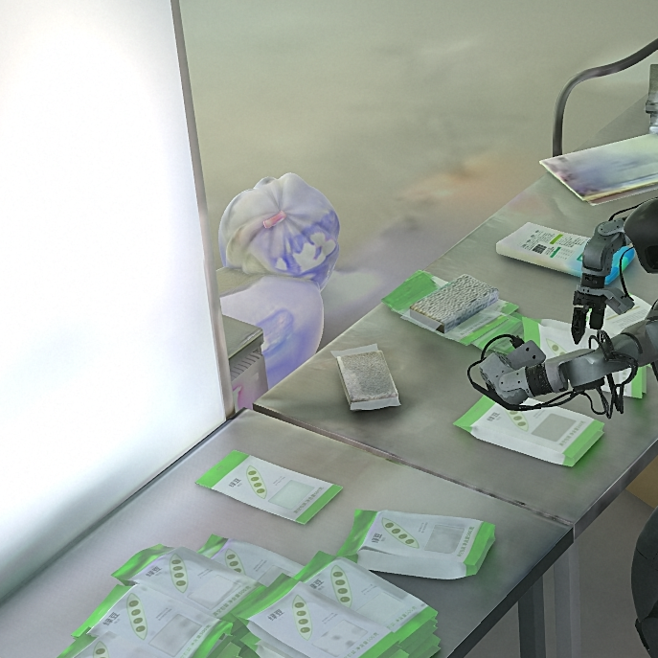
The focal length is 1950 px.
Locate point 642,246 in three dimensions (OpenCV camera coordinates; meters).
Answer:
(0.594, -0.156, 3.690)

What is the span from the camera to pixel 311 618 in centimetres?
332.1

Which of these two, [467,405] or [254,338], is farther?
[254,338]

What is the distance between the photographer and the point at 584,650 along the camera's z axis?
14.830ft

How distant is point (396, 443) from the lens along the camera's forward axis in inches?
155.53

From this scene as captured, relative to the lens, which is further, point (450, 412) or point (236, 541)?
point (450, 412)

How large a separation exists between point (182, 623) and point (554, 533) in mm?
761

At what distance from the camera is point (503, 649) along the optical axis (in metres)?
4.55

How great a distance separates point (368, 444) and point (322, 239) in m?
1.73

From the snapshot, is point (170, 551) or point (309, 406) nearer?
point (170, 551)

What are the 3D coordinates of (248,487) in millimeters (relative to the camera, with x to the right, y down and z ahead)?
(-160, 314, 3866)

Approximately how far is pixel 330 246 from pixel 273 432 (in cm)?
168.7

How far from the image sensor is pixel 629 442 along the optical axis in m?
3.88

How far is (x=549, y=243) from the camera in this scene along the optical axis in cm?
452.5

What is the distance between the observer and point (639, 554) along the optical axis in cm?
395.5

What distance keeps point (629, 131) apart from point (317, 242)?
3.385 feet

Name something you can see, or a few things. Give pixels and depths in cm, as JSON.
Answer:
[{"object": "rectangular block", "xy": [457, 307], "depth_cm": 428.3}, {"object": "finished pack", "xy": [190, 583], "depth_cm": 342.1}]

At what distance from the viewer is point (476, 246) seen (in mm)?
4599
